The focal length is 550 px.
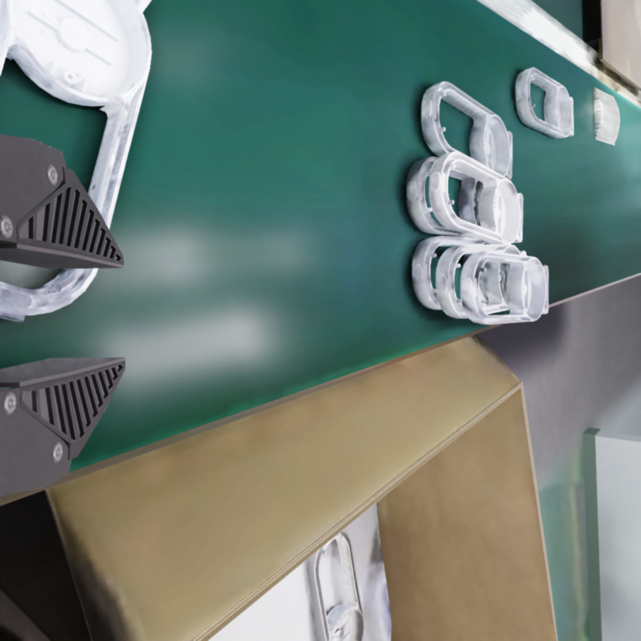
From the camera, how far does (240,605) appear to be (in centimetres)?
27.7

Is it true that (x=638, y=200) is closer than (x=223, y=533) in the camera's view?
No

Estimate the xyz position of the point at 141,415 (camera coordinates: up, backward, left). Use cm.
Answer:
(-4.8, -27.8, 9.0)

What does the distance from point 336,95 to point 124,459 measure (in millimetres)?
279

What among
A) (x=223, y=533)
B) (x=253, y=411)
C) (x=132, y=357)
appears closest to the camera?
(x=132, y=357)

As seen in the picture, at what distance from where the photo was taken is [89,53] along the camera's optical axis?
0.832 feet

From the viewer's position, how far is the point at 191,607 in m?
0.267

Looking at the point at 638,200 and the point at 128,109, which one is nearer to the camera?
the point at 128,109

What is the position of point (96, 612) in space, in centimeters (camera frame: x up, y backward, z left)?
(-13.2, -24.9, 10.1)

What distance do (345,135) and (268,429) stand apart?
0.216 meters

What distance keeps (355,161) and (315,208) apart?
0.061 metres

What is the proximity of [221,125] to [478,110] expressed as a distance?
0.311 meters

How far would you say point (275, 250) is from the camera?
1.139 ft

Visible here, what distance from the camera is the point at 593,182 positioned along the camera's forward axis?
867 mm

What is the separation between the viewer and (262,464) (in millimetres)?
345

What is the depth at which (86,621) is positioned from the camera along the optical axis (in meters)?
0.246

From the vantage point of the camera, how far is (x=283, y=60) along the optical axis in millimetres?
352
